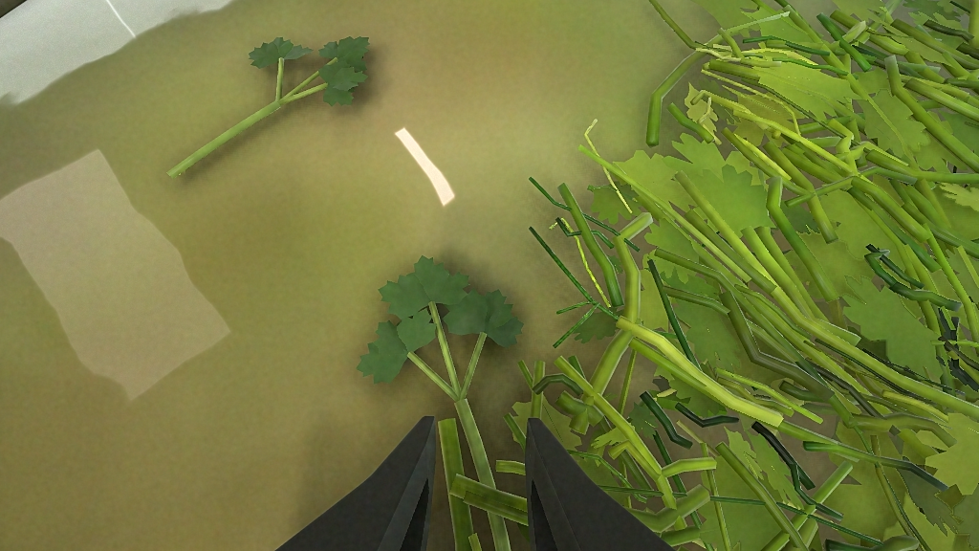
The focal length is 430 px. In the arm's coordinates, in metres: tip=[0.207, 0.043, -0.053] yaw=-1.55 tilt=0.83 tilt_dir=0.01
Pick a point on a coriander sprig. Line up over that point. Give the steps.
Coriander sprig: pixel (469, 310)
Going straight down, the gripper lands at: (480, 438)
Gap right in the image ~ -0.004 m
Gap up in the image ~ 0.036 m
Image right, in the arm's axes = (cos(yaw), sin(yaw)) = (cos(-1.55), sin(-1.55)) = (0.021, -1.000)
Image up, in the arm's axes = (-sin(yaw), cos(yaw)) = (1.000, 0.021)
Move = gap right * image right + gap up * image up = -0.004 * (0.021, -1.000) + 0.036 * (1.000, 0.021) = (0.036, 0.005) m
New position = tip + move = (0.207, 0.043) + (0.036, 0.005) = (0.243, 0.048) m
Length of the move = sqrt(0.036**2 + 0.005**2) = 0.036 m
Already lined up (within 0.02 m)? 0.036 >= 0.02, so no
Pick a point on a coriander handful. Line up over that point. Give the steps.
Coriander handful: pixel (725, 215)
Going straight down, the gripper lands at: (480, 438)
Gap right in the image ~ 0.086 m
Gap up in the image ~ 0.075 m
Image right, in the arm's axes = (cos(yaw), sin(yaw)) = (cos(-1.55), sin(-1.55)) = (0.021, -1.000)
Image up, in the arm's axes = (-sin(yaw), cos(yaw)) = (1.000, 0.021)
Move = gap right * image right + gap up * image up = 0.086 * (0.021, -1.000) + 0.075 * (1.000, 0.021) = (0.077, -0.084) m
New position = tip + move = (0.207, 0.043) + (0.077, -0.084) = (0.284, -0.041) m
Length of the move = sqrt(0.077**2 + (-0.084)**2) = 0.114 m
Already lined up (within 0.02 m)? 0.114 >= 0.02, so no
